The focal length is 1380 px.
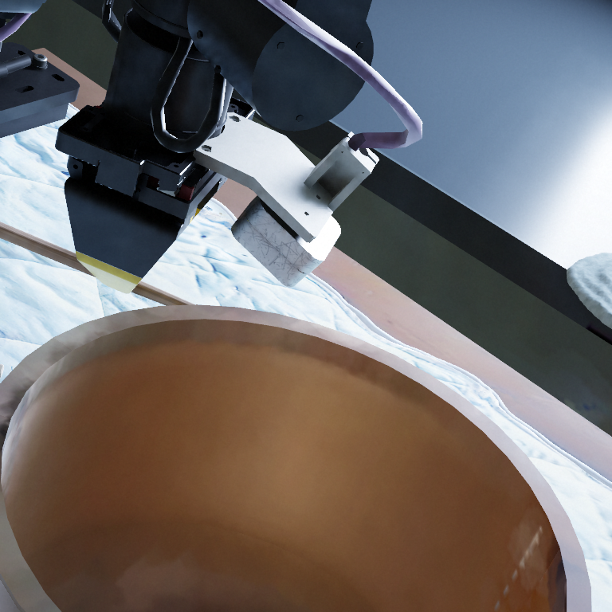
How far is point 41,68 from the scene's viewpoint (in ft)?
3.15

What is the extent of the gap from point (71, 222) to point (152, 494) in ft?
0.46

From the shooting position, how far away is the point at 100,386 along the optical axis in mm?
557

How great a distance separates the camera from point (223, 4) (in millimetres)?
555

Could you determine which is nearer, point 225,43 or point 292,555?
point 225,43

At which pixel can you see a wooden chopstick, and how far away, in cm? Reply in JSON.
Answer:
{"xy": [17, 237], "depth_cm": 70.9}

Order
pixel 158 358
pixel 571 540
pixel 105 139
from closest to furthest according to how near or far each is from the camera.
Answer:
pixel 571 540 → pixel 158 358 → pixel 105 139

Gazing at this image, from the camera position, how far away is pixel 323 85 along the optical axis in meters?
0.56

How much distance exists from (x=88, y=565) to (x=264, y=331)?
13.4 centimetres

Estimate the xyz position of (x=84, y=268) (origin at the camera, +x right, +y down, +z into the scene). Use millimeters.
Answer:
(-113, -19, 706)

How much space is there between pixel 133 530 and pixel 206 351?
0.336ft

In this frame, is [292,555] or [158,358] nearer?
[158,358]

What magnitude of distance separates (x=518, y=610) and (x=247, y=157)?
240mm

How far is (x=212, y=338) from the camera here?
575mm

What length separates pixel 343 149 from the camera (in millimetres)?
652

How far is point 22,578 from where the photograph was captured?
0.43 m

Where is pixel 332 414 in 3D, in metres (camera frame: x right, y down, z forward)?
(0.012, 0.047, 0.600)

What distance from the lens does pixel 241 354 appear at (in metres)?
0.58
